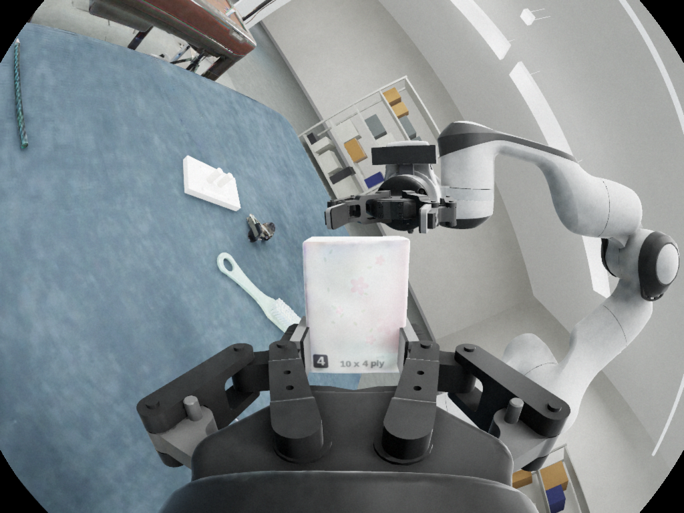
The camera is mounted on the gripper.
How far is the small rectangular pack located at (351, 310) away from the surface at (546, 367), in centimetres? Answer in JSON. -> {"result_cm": 48.4}
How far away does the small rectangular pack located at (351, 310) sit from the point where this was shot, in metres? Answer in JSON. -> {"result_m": 0.132}
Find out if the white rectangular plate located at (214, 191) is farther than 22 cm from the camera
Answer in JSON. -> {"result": true}
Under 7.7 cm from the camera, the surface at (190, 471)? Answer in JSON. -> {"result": false}
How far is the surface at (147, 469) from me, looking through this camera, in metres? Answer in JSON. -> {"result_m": 0.121}
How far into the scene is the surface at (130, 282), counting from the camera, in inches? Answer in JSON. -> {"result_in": 7.5}
